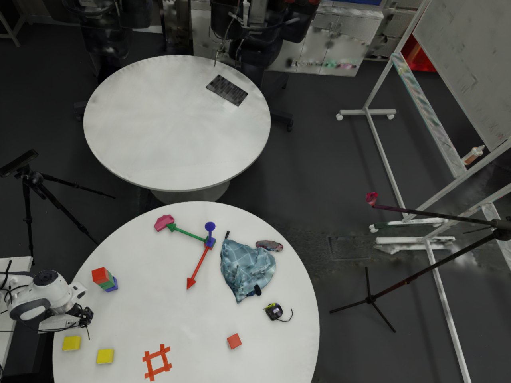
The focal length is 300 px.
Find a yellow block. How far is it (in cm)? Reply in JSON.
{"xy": [72, 342], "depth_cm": 126.5}
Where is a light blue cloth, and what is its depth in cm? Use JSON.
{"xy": [242, 279], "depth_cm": 147.1}
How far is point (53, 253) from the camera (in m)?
2.194
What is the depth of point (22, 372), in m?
1.662
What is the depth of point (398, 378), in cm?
204.0
